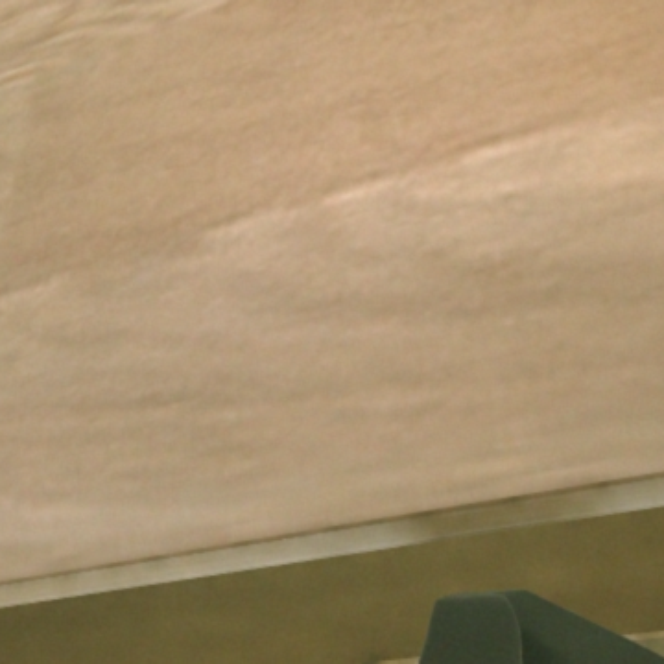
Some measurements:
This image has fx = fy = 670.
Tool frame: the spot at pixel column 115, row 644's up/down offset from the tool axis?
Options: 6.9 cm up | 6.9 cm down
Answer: 6.9 cm down
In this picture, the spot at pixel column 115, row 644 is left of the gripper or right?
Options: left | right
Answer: left
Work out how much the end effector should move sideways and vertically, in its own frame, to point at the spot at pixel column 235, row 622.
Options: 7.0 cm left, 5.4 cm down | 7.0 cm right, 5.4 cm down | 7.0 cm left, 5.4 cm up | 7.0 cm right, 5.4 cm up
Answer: 7.0 cm left, 5.4 cm down
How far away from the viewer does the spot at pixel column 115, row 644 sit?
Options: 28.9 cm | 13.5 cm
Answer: 28.9 cm
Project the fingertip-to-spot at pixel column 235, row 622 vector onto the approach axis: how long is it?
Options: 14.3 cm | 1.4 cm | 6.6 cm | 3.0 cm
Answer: 14.3 cm
